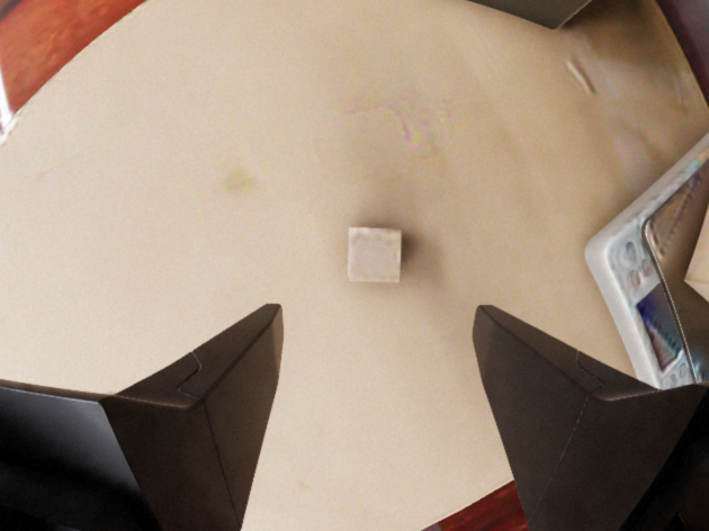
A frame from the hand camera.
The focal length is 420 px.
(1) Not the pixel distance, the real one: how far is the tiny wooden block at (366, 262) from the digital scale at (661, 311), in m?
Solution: Around 0.138 m.
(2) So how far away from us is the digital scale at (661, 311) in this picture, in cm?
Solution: Around 15.5 cm.
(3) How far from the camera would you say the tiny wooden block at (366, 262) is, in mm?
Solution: Around 146 mm.
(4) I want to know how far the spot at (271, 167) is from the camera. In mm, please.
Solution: Around 162 mm.
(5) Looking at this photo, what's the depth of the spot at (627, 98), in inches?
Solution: Around 6.5 in.
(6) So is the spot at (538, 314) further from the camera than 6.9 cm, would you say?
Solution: Yes.
